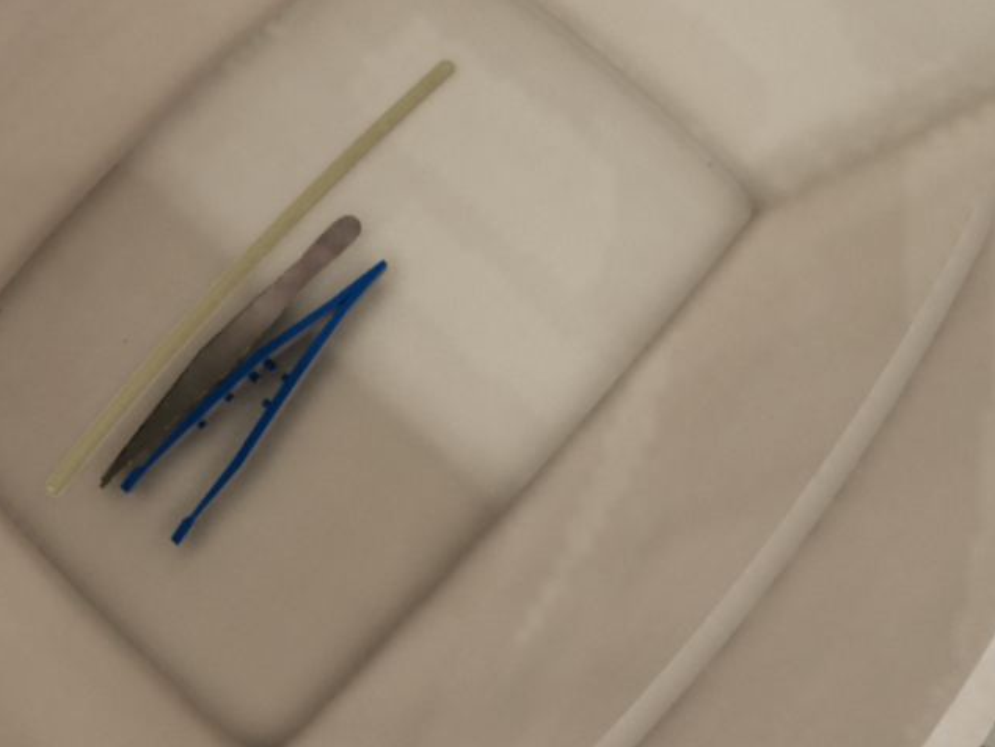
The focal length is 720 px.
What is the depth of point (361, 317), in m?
0.23
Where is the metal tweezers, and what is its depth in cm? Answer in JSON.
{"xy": [347, 229], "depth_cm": 22.4}
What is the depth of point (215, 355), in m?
0.22
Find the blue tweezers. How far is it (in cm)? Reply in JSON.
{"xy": [344, 305], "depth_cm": 21.6}
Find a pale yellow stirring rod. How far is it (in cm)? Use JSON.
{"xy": [240, 273], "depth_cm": 21.7}
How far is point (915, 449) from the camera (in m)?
0.09
